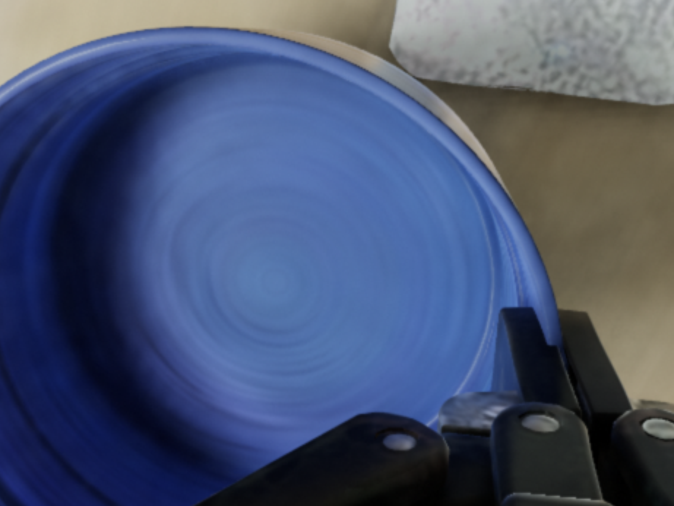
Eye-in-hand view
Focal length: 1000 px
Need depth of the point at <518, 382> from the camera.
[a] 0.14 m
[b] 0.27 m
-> [a]
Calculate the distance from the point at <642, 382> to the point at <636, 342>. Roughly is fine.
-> 0.01 m
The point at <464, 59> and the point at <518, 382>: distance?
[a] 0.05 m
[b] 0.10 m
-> [b]
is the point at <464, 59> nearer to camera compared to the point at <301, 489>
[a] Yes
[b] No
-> [b]
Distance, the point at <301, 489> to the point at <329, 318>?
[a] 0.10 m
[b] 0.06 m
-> [a]
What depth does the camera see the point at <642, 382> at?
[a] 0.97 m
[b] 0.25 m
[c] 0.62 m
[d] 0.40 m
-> [b]
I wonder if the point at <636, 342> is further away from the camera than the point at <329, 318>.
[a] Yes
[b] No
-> [a]
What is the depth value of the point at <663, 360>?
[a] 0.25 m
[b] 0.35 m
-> [a]
